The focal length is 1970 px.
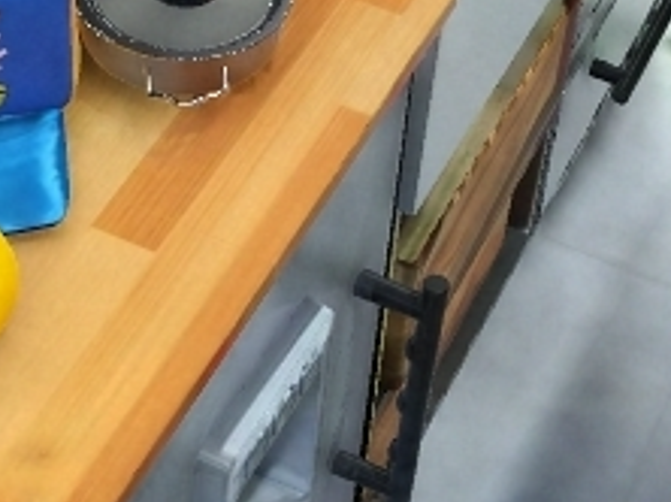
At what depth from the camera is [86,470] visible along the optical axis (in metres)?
0.755

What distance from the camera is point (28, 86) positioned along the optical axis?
850 millimetres

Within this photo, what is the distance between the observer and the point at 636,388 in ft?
5.014

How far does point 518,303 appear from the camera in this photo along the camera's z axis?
5.174ft

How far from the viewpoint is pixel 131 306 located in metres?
0.808

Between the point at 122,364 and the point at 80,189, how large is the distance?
96mm

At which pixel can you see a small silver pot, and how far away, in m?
[122,61], 0.873 m

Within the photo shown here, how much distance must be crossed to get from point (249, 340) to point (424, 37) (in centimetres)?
16.4

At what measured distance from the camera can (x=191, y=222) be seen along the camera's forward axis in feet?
2.759

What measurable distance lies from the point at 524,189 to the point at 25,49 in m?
0.734

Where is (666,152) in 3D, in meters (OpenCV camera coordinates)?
(0.288, -0.085, 1.701)

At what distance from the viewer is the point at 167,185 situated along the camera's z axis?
2.801 ft

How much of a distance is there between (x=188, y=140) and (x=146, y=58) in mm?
40

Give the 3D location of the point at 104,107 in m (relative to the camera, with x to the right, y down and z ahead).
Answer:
(-0.103, -0.064, 0.883)

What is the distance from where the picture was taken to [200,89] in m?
0.880
